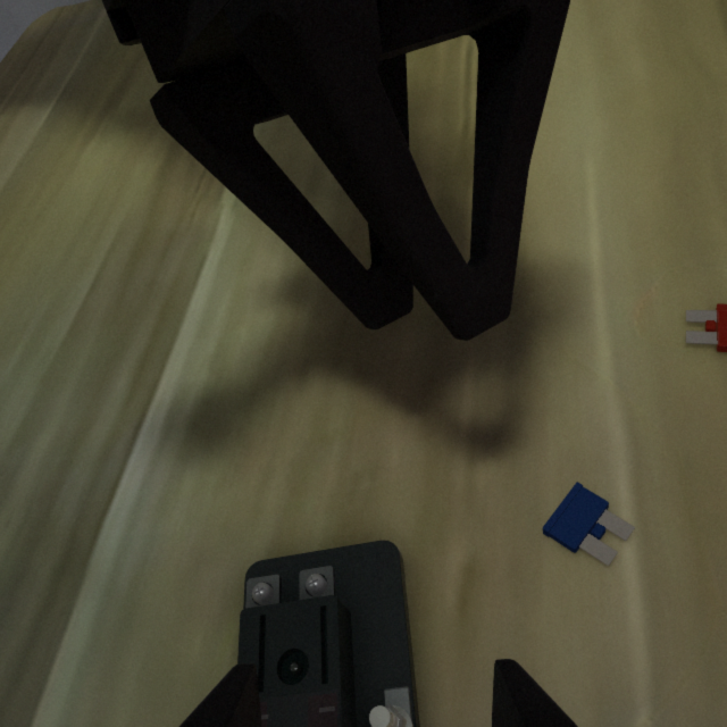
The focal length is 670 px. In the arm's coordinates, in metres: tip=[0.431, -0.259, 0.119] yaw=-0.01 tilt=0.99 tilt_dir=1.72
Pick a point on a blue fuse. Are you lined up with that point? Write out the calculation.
Blue fuse: pixel (579, 509)
Going straight down, the gripper lands: below the image
Gap right in the image ≈ 0.042 m
Gap up in the image ≈ 0.058 m
Image right, in the arm's axes = (cos(yaw), sin(yaw)) = (cos(-0.01), sin(-0.01)) = (1.000, -0.010)
Image up, in the arm's axes = (-sin(yaw), cos(yaw)) = (0.010, 1.000)
Move = gap right · image right + gap up · image up = 0.042 · (1.000, -0.010) + 0.058 · (0.010, 1.000) = (0.043, 0.058) m
New position = tip + move = (0.431, -0.259) + (0.043, 0.058) = (0.474, -0.201) m
Distance to move = √(0.043² + 0.058²) = 0.072 m
Lined up (within 0.02 m)? 0.072 ≥ 0.02, so no
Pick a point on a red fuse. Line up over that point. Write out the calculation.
Red fuse: pixel (719, 329)
Going straight down, the gripper lands: below the image
Gap right in the image ≈ 0.095 m
Gap up in the image ≈ 0.113 m
Image right, in the arm's axes = (cos(yaw), sin(yaw)) = (cos(-0.01), sin(-0.01)) = (1.000, -0.010)
Image up, in the arm's axes = (-sin(yaw), cos(yaw)) = (0.010, 1.000)
Move = gap right · image right + gap up · image up = 0.095 · (1.000, -0.010) + 0.113 · (0.010, 1.000) = (0.096, 0.112) m
New position = tip + move = (0.431, -0.259) + (0.096, 0.112) = (0.527, -0.147) m
Distance to move = √(0.096² + 0.112²) = 0.148 m
Already lined up (within 0.02 m)? 0.148 ≥ 0.02, so no
